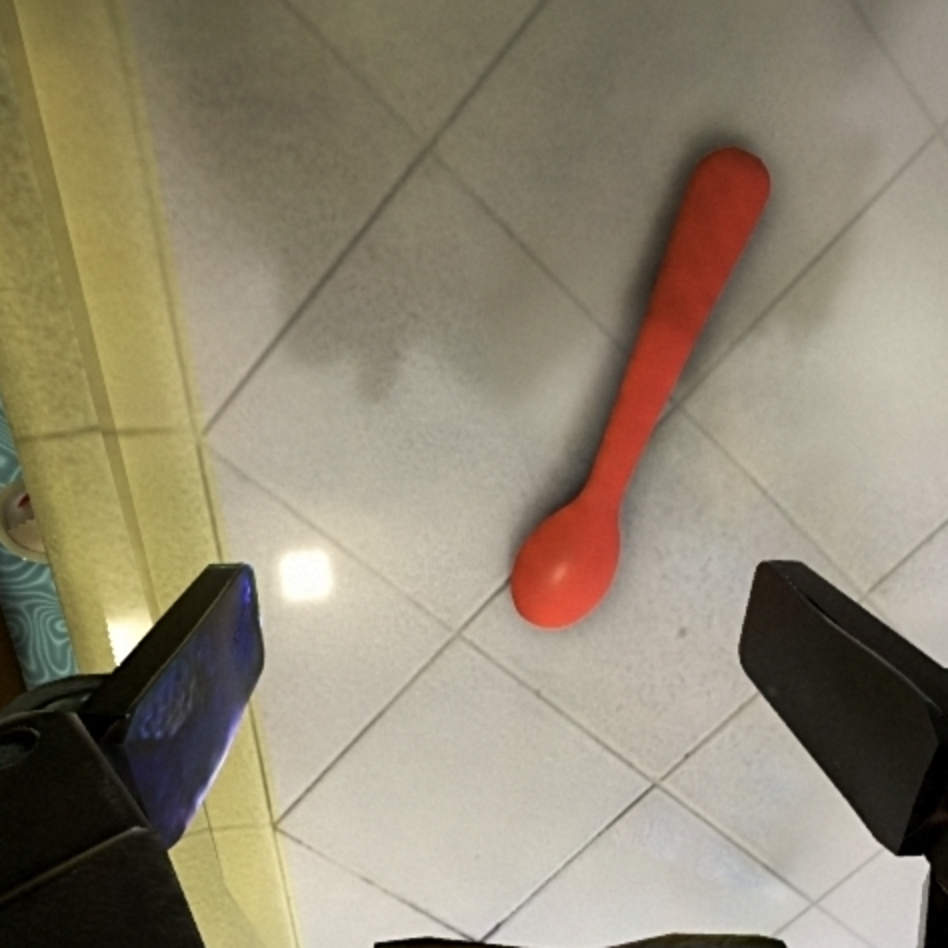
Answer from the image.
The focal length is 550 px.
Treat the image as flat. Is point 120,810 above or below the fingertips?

below

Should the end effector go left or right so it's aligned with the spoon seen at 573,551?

right

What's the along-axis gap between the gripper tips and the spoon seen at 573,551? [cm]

around 6.1 centimetres

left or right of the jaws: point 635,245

right

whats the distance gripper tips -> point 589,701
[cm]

around 12.2 centimetres

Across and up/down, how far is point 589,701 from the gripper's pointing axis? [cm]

right 4.2 centimetres, then down 9.2 centimetres

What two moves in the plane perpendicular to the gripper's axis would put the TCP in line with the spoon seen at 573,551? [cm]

right 2.9 centimetres, then down 2.5 centimetres

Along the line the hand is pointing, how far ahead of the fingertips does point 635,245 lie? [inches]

around 3.2 inches

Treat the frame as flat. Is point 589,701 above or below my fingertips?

below

